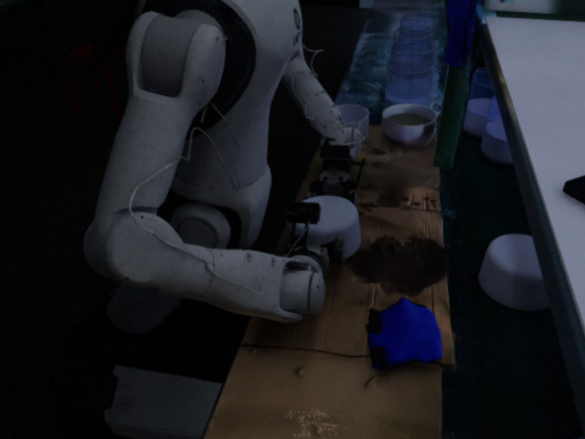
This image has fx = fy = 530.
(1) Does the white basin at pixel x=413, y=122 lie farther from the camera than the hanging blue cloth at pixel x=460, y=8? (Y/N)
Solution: Y
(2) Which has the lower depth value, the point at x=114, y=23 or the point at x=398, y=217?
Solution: The point at x=114, y=23 is closest.
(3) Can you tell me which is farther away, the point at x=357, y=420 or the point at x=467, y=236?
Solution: Looks like the point at x=467, y=236.
